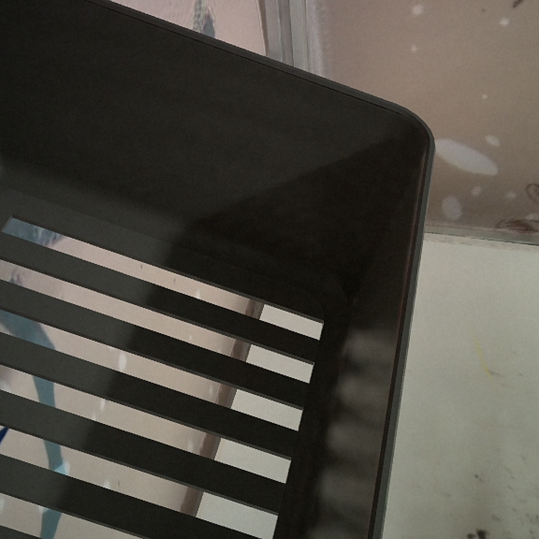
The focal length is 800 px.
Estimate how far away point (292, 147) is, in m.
0.200
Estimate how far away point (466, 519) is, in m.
0.521
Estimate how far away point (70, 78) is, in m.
0.199
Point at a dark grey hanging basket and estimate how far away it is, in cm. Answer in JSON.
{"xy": [41, 146], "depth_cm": 21.8}
